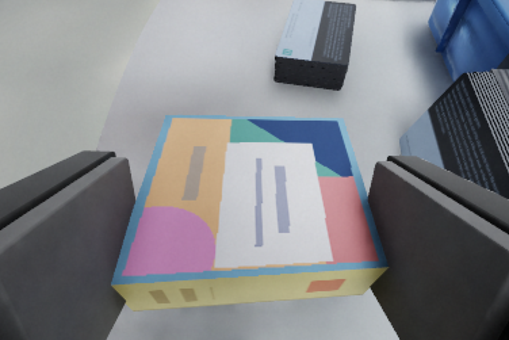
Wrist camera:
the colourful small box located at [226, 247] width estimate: 0.05 m
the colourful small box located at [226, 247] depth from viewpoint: 0.06 m
